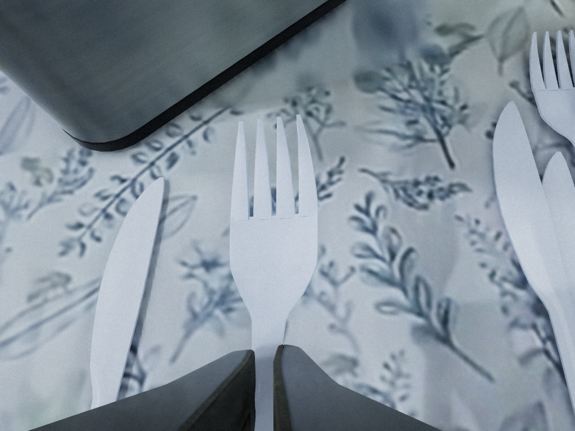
Q: Depth of pixel (451,102) from the viewer? Report lengths in inches.
A: The estimated depth of pixel (451,102) from the camera is 7.2 inches.
Q: From where the camera is, is the white fork seen at (560,120) the more distant one compared to pixel (297,370)? Write 1 for yes and 0 for no.
A: 1
Q: distance from camera to pixel (251,201)? Report lengths in inches.
A: Pixel (251,201) has a depth from the camera of 6.8 inches.
Q: I'd like the distance from the camera to the white knife seen at (522,214). Report lengths in inches.
A: The distance from the camera to the white knife seen at (522,214) is 6.4 inches.
Q: I'd like to know the distance between the white knife seen at (522,214) and pixel (412,22). Report lengths in inches.
A: The segment joining the white knife seen at (522,214) and pixel (412,22) has a length of 4.0 inches.
Q: please estimate depth for pixel (425,216)
Report lengths in inches.
A: The distance from the camera to pixel (425,216) is 6.6 inches.
Q: What's the range from the camera to pixel (112,159)? Report lengths in inches.
A: The camera is separated from pixel (112,159) by 7.1 inches.
